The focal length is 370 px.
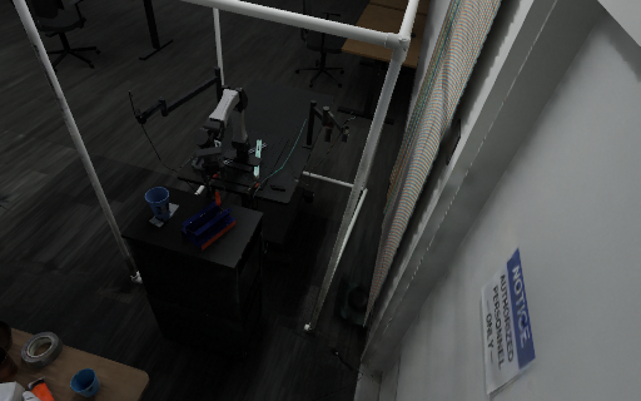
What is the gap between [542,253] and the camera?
75.8 cm

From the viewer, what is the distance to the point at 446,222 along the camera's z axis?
1280 millimetres

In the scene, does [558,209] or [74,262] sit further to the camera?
[74,262]

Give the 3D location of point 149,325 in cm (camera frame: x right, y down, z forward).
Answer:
(-103.6, 75.5, 224.9)

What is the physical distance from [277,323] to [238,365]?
33.2 centimetres

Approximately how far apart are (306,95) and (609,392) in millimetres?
2359

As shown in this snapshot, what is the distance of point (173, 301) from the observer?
6.038ft

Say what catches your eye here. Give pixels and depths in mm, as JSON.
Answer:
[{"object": "blue rack", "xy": [202, 231], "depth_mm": 1477}, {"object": "small blue cup", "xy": [89, 382], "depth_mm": 1345}]

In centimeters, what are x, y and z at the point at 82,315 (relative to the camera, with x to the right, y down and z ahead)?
(-144.4, 69.3, 224.6)

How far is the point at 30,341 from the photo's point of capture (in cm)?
138.2

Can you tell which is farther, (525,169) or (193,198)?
(193,198)

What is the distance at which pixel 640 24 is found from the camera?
411 mm

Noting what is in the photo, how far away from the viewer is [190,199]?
1.70 meters

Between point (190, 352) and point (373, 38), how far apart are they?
6.472 feet

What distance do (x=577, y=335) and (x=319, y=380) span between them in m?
1.80

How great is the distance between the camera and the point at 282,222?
104.43 inches

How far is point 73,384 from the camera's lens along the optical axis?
4.193ft

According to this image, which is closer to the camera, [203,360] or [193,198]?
[193,198]
